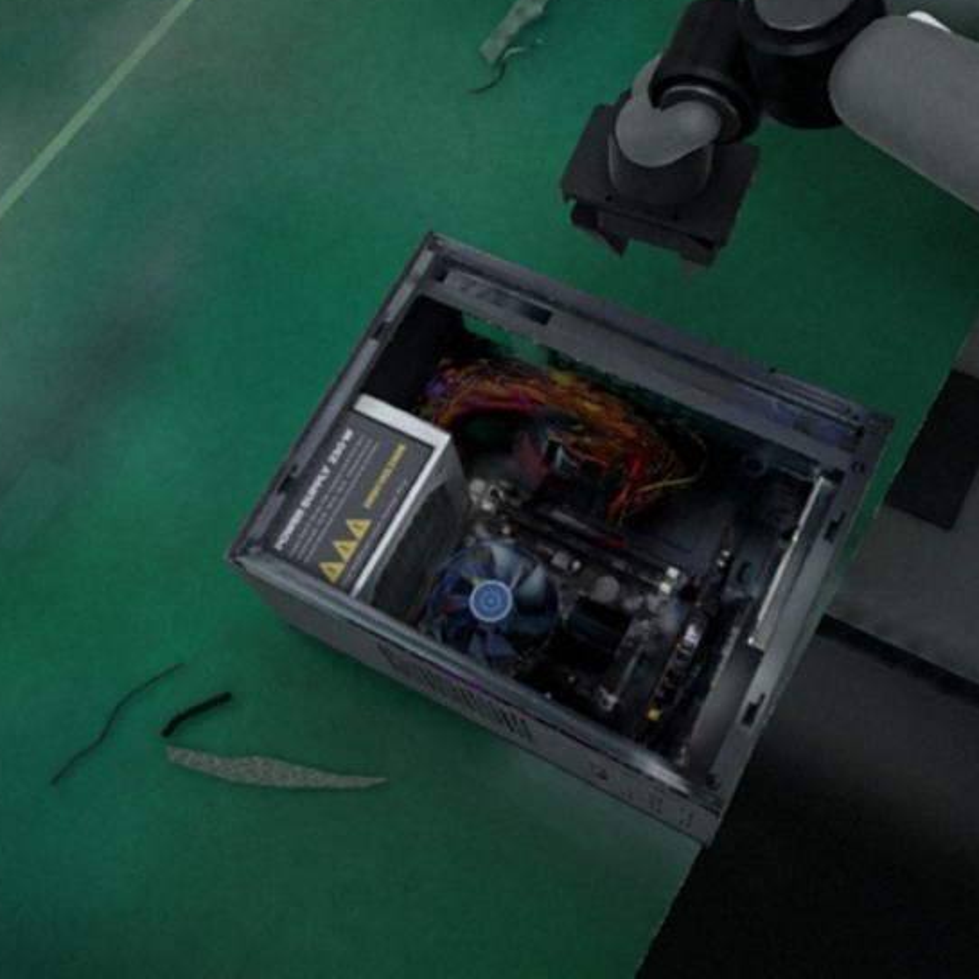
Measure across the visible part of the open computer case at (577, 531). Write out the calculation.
Actual span ~ 34.6 cm
Edge pixels: (312, 413), (804, 632)
Span in the image = sqrt((804 - 312)**2 + (632 - 413)**2) = 539 px
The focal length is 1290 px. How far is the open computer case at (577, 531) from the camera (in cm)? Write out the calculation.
Depth = focal length * actual span / span in the image = 1290 * 34.6 / 539 = 82.8 cm
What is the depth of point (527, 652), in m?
0.91
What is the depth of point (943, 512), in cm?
151.2
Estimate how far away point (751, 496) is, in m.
0.97
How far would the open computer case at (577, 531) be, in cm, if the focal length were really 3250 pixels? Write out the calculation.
Depth = focal length * actual span / span in the image = 3250 * 34.6 / 539 = 208.6 cm
